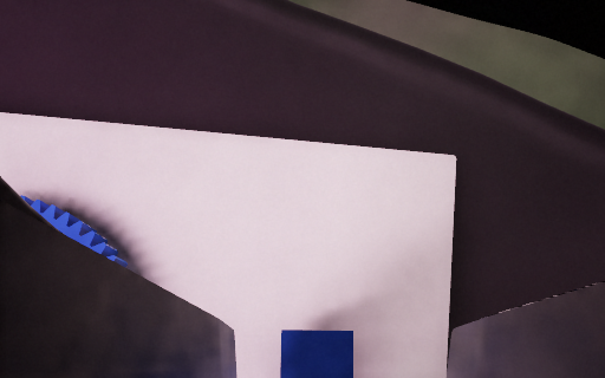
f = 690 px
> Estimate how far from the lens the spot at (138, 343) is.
Close to 4.7 centimetres.
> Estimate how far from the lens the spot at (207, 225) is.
Close to 14.5 centimetres.
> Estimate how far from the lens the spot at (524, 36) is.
Close to 97.3 centimetres.
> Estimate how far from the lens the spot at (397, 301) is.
Close to 14.1 centimetres.
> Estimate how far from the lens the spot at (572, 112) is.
Close to 94.7 centimetres.
